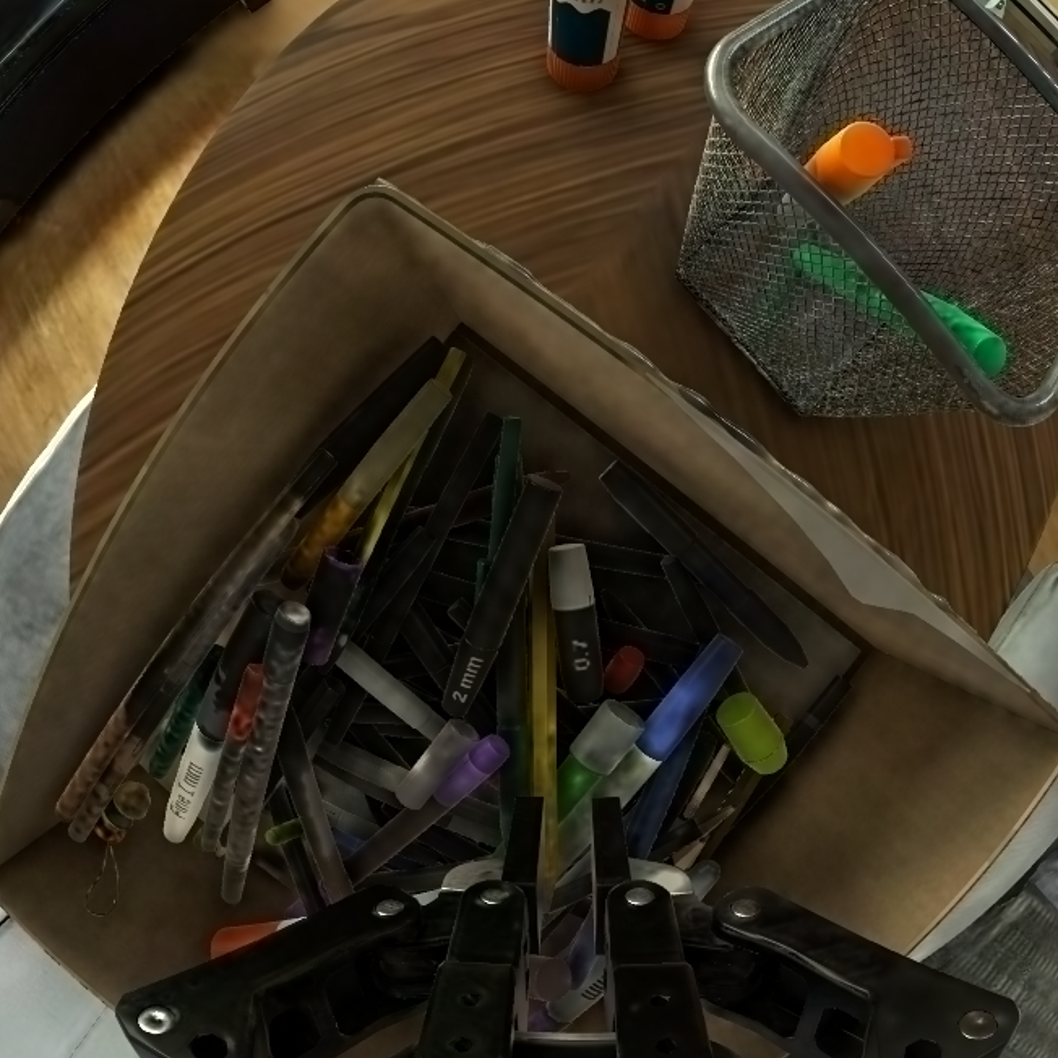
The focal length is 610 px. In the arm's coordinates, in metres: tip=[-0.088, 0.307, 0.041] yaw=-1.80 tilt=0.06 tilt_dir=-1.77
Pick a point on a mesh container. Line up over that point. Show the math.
Mesh container: at (752, 245)
Where the gripper would land: (564, 792)
Offset right in the picture ≈ 0.071 m
Offset up in the picture ≈ 0.172 m
Picture right, in the arm's axes = (cos(yaw), sin(yaw)) = (cos(-1.80), sin(-1.80)) = (-0.227, -0.974)
Picture up, in the arm's axes = (-sin(yaw), cos(yaw)) = (0.974, -0.227)
Move = offset right × picture right + offset up × picture up = 0.071 × (-0.227, -0.974) + 0.172 × (0.974, -0.227) = (0.151, -0.108) m
Target = tip + move = (-0.088, 0.307) + (0.151, -0.108) = (0.063, 0.199) m
Length of the move = √(0.151² + (-0.108)²) = 0.186 m
Lined up before the move (within 0.02 m)? 0.186 ≥ 0.02, so no
